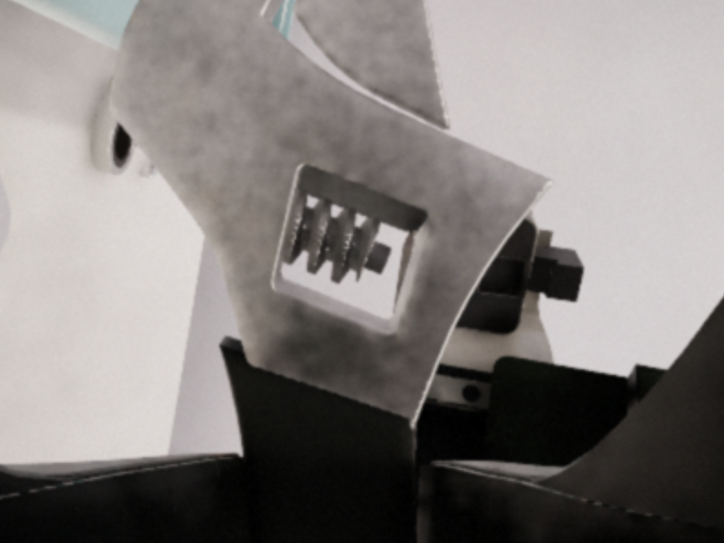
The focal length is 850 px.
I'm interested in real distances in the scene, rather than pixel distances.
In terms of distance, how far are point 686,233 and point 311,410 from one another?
0.65m

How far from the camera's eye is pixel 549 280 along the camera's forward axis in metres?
0.29

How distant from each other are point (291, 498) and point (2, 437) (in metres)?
0.32

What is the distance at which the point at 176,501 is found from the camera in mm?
74

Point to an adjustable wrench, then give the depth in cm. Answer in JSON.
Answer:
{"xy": [200, 42], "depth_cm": 9.4}

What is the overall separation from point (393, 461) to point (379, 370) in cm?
1.1

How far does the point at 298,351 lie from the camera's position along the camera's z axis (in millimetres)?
100

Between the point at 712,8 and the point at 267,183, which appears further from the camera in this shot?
the point at 712,8

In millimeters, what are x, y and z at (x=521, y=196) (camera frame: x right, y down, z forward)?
(18, -9, 96)

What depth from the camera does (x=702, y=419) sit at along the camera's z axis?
2.5 cm

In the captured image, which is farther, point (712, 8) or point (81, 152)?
point (712, 8)

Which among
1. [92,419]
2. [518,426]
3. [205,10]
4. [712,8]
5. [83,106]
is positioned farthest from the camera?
[712,8]

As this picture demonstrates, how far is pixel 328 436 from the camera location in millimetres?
102

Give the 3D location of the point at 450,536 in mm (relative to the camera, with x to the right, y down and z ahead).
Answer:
(9, 25, 82)

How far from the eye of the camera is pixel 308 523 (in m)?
0.10

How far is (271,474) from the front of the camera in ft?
0.34

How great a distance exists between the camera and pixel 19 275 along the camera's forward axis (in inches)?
14.50
